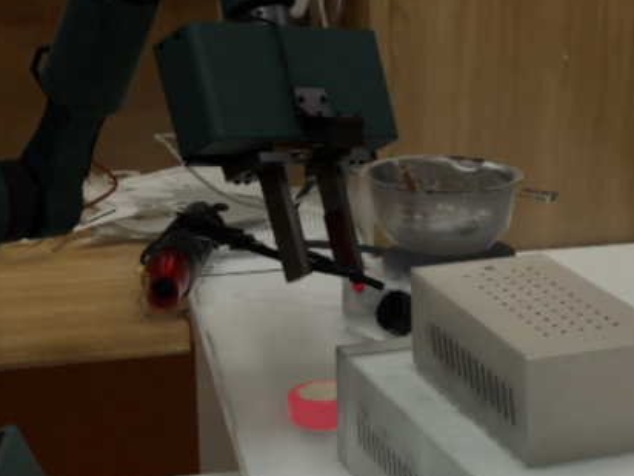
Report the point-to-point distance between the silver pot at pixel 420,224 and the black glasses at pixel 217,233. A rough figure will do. Roughly 9 inches
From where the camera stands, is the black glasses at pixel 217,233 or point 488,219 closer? The black glasses at pixel 217,233
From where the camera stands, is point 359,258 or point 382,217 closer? Point 359,258
